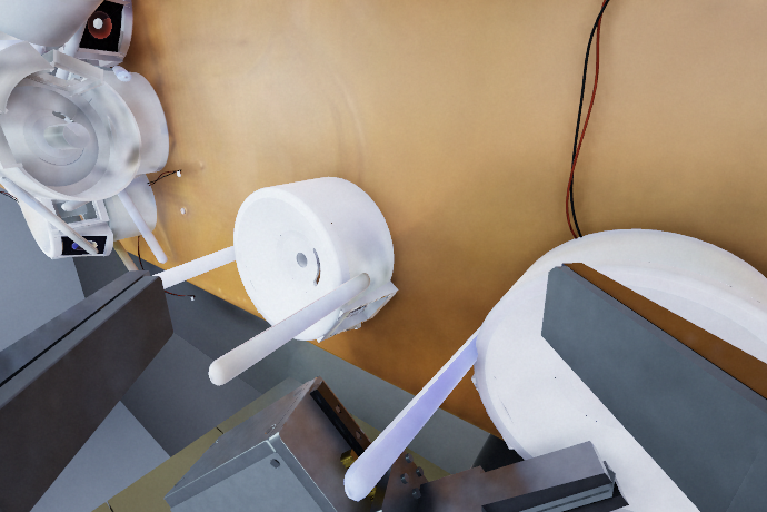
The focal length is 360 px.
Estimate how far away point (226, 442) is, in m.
0.18
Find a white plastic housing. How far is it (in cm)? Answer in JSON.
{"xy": [335, 227], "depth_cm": 19.3}
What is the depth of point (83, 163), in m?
0.31
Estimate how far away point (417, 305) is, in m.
0.23
